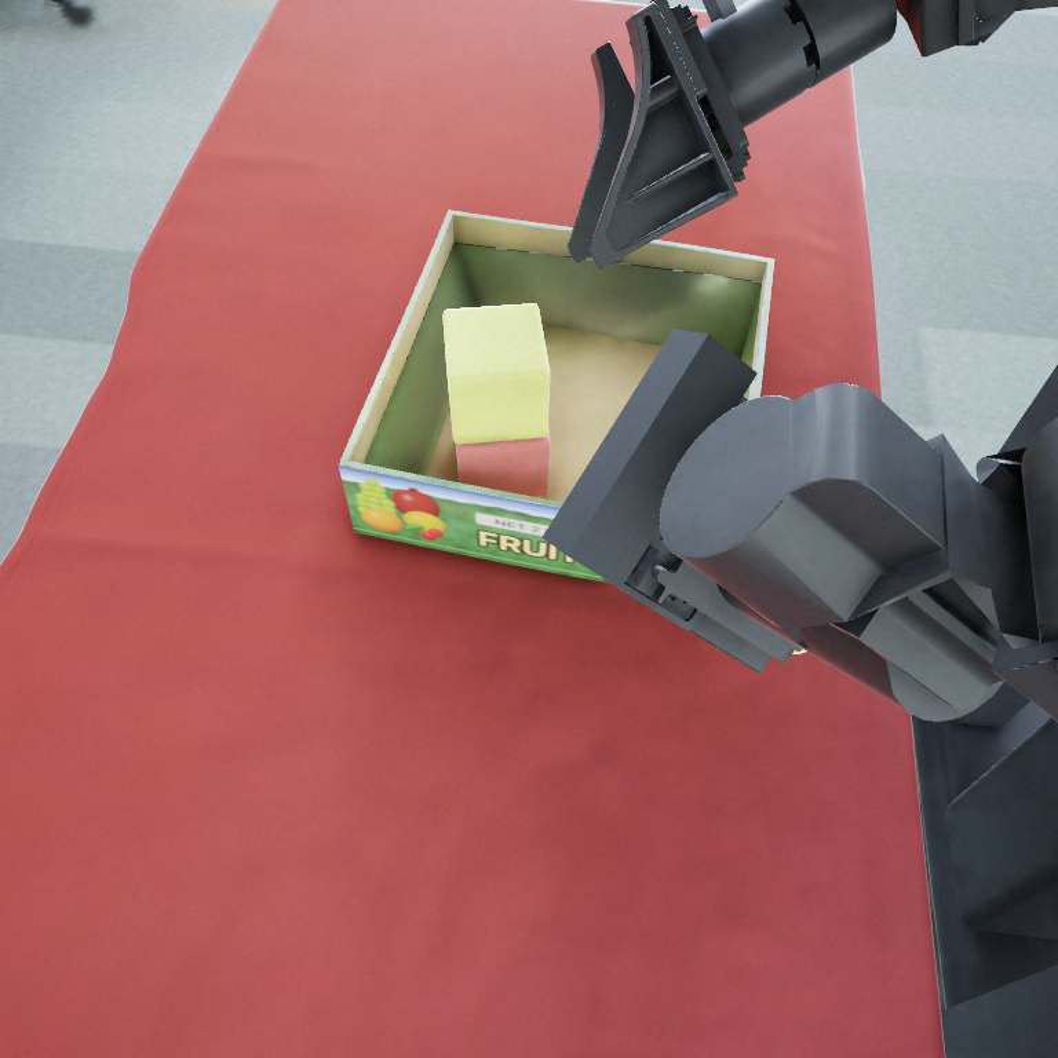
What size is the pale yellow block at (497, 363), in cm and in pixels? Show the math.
Physical size ~ 8.3 cm
Edge pixels: (493, 306), (503, 440)
Size in the image = sqrt((503 - 493)**2 + (440 - 306)**2) = 134 px
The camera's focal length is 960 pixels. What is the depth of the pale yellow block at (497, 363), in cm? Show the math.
Depth = focal length * physical size / size in the image = 960 * 8.3 / 134 = 59.5 cm
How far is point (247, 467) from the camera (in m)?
0.68
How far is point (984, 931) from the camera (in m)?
1.12
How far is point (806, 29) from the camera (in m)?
0.51
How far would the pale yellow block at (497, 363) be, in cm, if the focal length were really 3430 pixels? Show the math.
Depth = focal length * physical size / size in the image = 3430 * 8.3 / 134 = 212.5 cm
